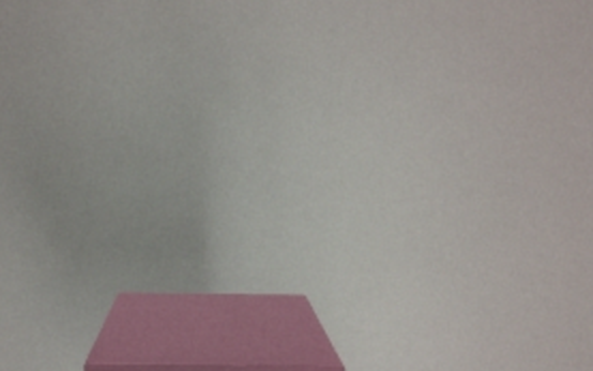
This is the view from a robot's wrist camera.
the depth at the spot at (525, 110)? About 31.6 cm
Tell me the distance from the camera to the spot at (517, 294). About 32.4 cm
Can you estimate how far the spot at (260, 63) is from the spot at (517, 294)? About 16.0 cm
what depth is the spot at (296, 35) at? About 29.7 cm
